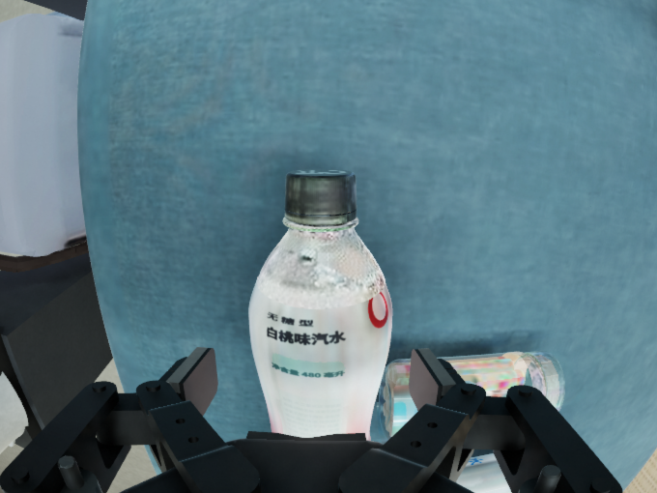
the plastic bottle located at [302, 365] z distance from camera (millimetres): 134
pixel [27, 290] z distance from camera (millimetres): 290
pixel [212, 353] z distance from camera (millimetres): 138
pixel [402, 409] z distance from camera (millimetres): 167
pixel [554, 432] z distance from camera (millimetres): 69
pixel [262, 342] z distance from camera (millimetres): 141
